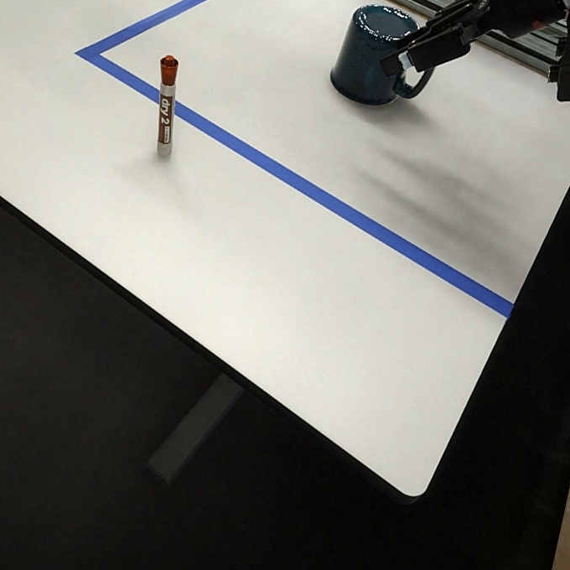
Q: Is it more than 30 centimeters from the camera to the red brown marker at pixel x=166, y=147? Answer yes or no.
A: yes
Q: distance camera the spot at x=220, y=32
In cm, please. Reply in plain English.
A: Seen from the camera, the spot at x=220, y=32 lies at a depth of 79.6 centimeters.
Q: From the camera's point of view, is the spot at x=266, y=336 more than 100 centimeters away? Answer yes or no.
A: no
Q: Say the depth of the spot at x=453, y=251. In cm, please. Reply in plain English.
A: Looking through the camera, the spot at x=453, y=251 is about 63.0 centimeters away.
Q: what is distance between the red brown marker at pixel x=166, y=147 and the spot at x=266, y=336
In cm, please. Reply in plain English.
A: Measured in 3D, the distance from the red brown marker at pixel x=166, y=147 to the spot at x=266, y=336 is 26.2 centimeters.
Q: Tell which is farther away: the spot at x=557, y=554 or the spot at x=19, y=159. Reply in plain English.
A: Ranking the spot at x=557, y=554 and the spot at x=19, y=159 by depth, the farther comes out as the spot at x=557, y=554.
